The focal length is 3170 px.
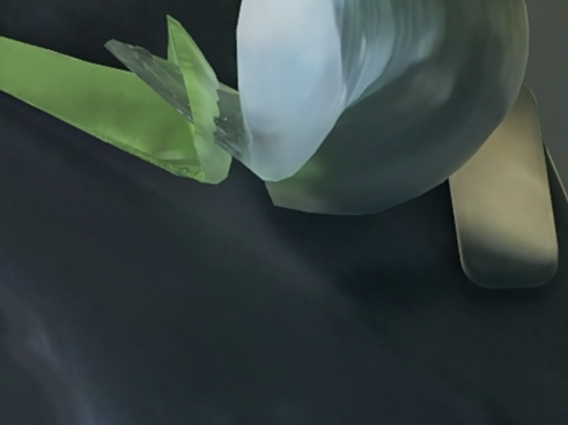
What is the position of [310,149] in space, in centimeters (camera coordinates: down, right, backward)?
(-1.2, 0.5, -62.7)

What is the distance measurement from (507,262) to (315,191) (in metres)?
0.06

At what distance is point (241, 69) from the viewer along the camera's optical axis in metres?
0.60

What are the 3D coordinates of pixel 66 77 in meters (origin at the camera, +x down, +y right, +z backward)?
(-0.032, -0.052, -0.765)

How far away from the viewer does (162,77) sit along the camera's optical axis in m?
0.68

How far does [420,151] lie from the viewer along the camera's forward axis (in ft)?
2.36

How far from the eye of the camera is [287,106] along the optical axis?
0.61 meters

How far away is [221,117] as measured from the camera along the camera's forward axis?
2.181ft

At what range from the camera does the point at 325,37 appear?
607 millimetres

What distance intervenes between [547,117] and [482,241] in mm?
184

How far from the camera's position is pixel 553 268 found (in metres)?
0.76

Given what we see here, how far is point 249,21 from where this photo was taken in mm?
588

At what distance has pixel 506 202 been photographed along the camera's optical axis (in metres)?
0.76

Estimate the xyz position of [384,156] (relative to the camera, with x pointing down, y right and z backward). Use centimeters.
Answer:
(-1.3, 2.3, -71.6)
